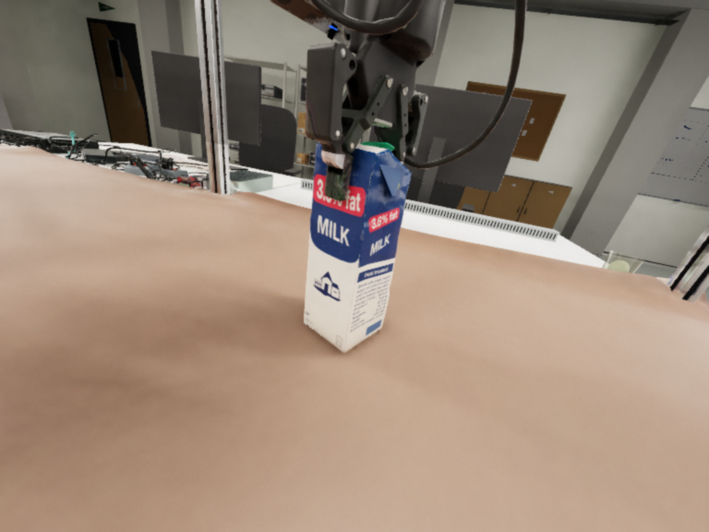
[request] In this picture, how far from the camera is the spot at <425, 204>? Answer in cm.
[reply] Roughly 111.5 centimeters.
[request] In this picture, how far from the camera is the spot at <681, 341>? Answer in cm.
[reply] Roughly 45.1 centimeters.
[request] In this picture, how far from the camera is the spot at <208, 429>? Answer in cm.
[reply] Roughly 20.1 centimeters.
